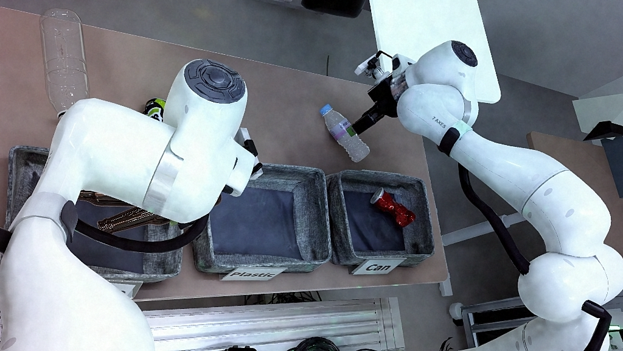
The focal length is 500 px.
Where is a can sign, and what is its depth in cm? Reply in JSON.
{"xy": [366, 265], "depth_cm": 119.0}
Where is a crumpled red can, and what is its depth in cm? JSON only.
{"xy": [407, 216], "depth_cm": 130.9}
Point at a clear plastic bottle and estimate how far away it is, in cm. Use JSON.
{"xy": [336, 125], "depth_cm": 129.3}
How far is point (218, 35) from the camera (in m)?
2.332
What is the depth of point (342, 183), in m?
1.288
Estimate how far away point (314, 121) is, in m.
1.315
